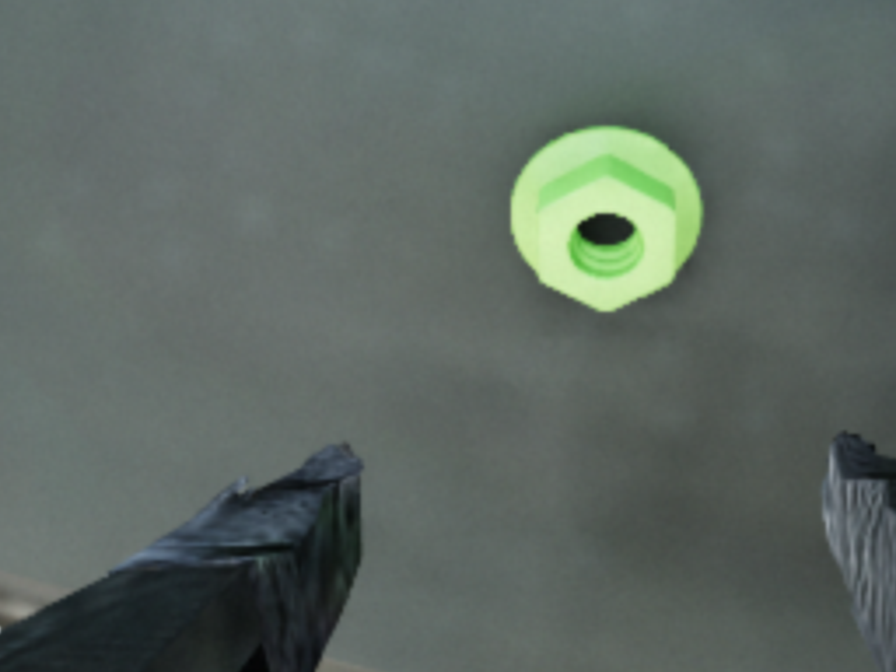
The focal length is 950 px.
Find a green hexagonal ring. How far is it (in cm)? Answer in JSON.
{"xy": [603, 274], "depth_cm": 16.8}
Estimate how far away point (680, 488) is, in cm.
20.7
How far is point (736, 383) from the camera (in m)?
0.194
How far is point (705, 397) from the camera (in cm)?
19.6
